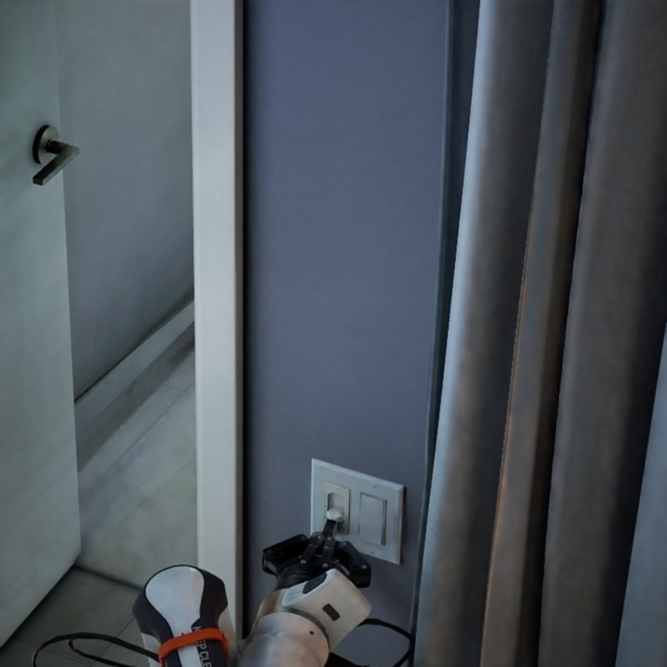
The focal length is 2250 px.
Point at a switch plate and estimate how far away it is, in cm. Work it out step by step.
Pixel: (349, 492)
Edge pixels: (310, 497), (402, 525)
Size in the image = sqrt((402 - 310)**2 + (525 - 497)**2) = 96 px
Actual size ~ 11.5 cm
Depth = focal length * actual size / size in the image = 2250 * 11.5 / 96 = 269.5 cm
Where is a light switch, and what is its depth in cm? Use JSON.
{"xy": [371, 513], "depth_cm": 258.8}
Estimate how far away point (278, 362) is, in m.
2.546
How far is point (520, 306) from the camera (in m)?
2.177
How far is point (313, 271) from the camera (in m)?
2.457
